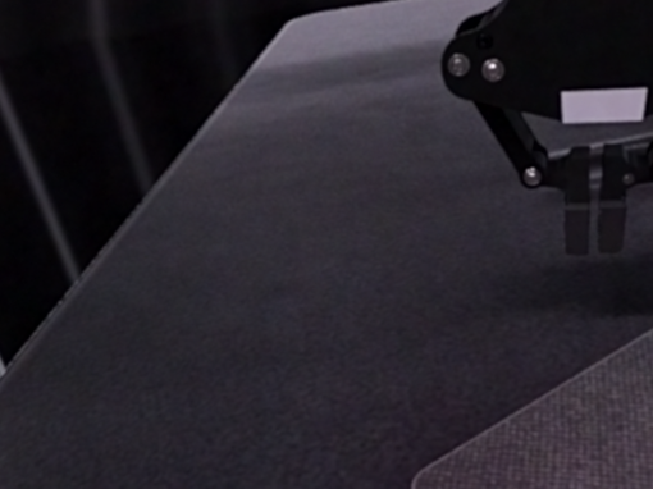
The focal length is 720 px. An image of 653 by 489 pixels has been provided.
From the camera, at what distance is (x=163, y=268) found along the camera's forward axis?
347 millimetres

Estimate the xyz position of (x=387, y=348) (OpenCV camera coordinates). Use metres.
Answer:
(0.022, 0.037, 0.252)

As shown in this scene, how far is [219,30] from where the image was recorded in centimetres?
106.4

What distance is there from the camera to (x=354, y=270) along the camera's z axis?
31.0 cm

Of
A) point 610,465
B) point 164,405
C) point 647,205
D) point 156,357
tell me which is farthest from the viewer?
point 647,205

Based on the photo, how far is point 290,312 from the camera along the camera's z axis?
28.7 centimetres

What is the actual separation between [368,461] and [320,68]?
525mm

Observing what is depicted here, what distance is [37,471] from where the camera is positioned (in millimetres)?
226

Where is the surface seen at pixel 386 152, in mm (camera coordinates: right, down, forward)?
(36, -54, 438)

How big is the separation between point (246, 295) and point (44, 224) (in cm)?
106.6

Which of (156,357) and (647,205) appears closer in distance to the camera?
(156,357)

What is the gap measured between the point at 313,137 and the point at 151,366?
257 mm

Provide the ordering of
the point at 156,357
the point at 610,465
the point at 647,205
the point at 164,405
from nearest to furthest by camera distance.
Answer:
the point at 610,465
the point at 164,405
the point at 156,357
the point at 647,205

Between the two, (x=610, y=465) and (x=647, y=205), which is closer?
(x=610, y=465)

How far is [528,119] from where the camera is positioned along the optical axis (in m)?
0.447

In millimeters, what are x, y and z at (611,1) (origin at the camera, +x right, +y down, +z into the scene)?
(75, -63, 192)

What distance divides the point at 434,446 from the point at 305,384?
55 mm

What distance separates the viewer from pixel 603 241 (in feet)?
0.751

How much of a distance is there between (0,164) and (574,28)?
1195 millimetres

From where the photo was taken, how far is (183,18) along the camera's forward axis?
3.568ft

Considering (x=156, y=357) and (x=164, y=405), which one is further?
(x=156, y=357)

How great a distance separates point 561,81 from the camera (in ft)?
0.675

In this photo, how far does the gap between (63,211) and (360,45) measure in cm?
66.1
